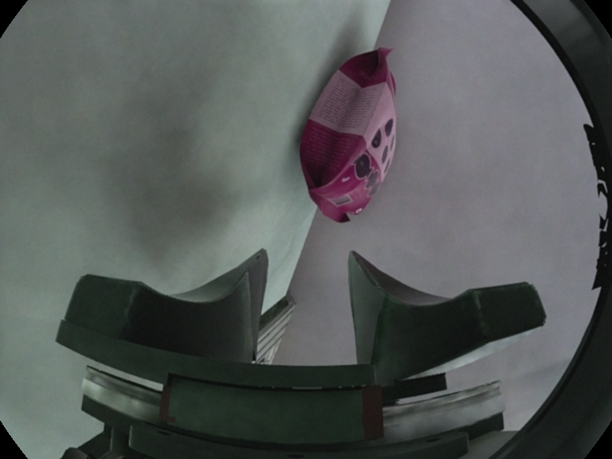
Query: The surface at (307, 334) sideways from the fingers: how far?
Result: 0.1 centimeters right
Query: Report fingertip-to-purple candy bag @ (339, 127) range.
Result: 10.7 centimeters
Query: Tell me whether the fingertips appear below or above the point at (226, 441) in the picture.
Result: above
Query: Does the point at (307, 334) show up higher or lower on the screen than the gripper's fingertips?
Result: lower
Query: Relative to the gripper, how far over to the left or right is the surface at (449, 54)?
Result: 20.7 centimeters right
